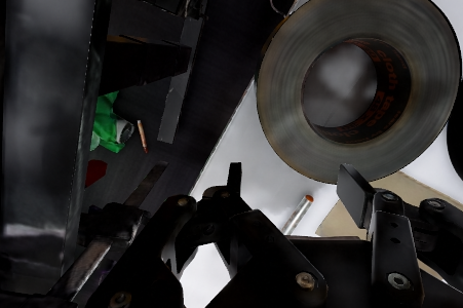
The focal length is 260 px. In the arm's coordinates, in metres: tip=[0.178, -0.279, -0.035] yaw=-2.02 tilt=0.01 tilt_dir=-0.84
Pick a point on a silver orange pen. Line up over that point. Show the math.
Silver orange pen: at (306, 204)
Where the gripper would land: (282, 156)
Gap right in the image ≈ 0.034 m
Gap up in the image ≈ -0.067 m
Image right, in the arm's axes = (cos(yaw), sin(yaw)) = (cos(-2.02), sin(-2.02)) = (-0.434, -0.901)
Image up, in the arm's axes = (-sin(yaw), cos(yaw)) = (0.901, -0.434)
Move = gap right × image right + gap up × image up = 0.034 × (-0.434, -0.901) + (-0.067) × (0.901, -0.434) = (-0.075, -0.002) m
New position = tip + move = (0.178, -0.279) + (-0.075, -0.002) = (0.103, -0.281) m
Length of the move = √((-0.075)² + (-0.002)²) = 0.075 m
Lined up to begin with (within 0.02 m)? 0.075 ≥ 0.02, so no
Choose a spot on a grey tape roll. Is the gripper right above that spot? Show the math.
Grey tape roll: at (372, 8)
Where the gripper would land: (282, 156)
Gap right in the image ≈ 0.052 m
Gap up in the image ≈ 0.106 m
Image right, in the arm's axes = (cos(yaw), sin(yaw)) = (cos(-2.02), sin(-2.02)) = (-0.434, -0.901)
Image up, in the arm's axes = (-sin(yaw), cos(yaw)) = (0.901, -0.434)
Move = gap right × image right + gap up × image up = 0.052 × (-0.434, -0.901) + 0.106 × (0.901, -0.434) = (0.073, -0.093) m
New position = tip + move = (0.178, -0.279) + (0.073, -0.093) = (0.251, -0.372) m
Length of the move = √(0.073² + (-0.093)²) = 0.118 m
Lined up (within 0.02 m)? 0.118 ≥ 0.02, so no
